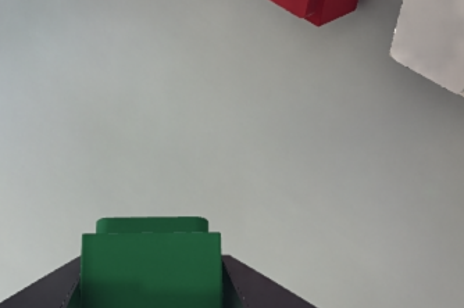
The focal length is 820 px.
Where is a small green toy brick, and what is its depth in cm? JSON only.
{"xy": [170, 271], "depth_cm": 18.3}
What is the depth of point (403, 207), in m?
0.30
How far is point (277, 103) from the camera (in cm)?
33.5
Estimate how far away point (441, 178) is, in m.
0.28
